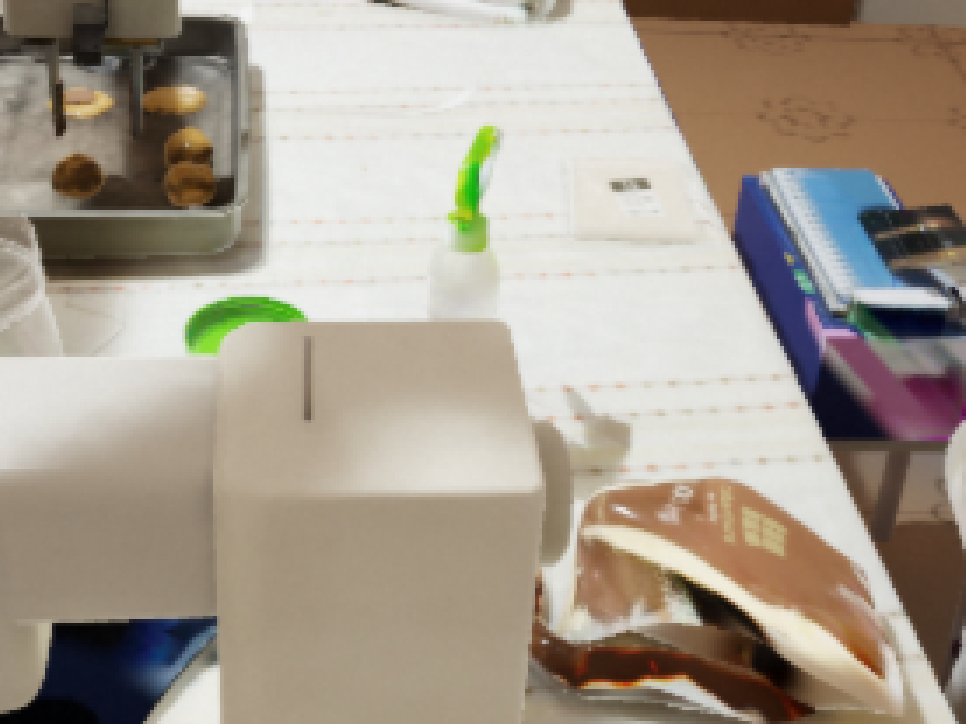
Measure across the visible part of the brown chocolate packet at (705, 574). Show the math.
True span: about 20.0 cm
Opposite edges: (575, 538), (881, 623)
Span in the image = sqrt((881 - 575)^2 + (623 - 538)^2) = 318 px
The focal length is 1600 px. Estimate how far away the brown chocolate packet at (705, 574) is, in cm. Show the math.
Distance from the camera = focal length * true span / span in the image = 1600 * 20.0 / 318 = 100.6 cm
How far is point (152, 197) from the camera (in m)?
1.452
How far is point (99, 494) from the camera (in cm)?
68.9
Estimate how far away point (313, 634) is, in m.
0.721
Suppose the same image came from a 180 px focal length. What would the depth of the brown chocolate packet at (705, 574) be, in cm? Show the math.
Distance from the camera = focal length * true span / span in the image = 180 * 20.0 / 318 = 11.3 cm
